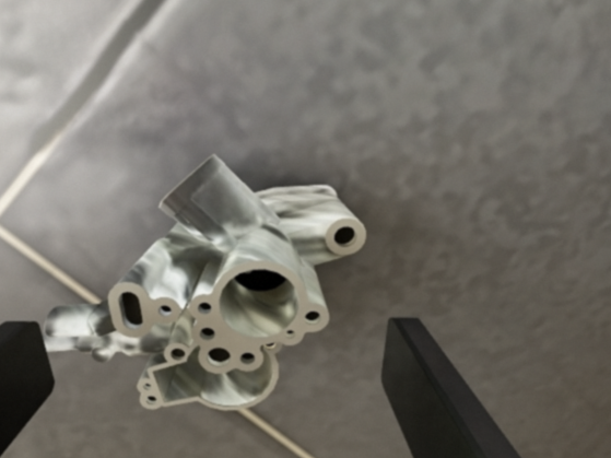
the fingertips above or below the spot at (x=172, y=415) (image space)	Above
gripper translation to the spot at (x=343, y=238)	Right 4.3 centimeters, then up 1.3 centimeters, then forward 2.9 centimeters
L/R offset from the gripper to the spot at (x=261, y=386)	Right 1.0 centimeters
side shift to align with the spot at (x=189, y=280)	Left 1.3 centimeters
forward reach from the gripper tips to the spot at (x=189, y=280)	1.2 centimeters
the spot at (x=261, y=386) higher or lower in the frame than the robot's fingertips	Lower
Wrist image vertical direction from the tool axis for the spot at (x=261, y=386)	Down
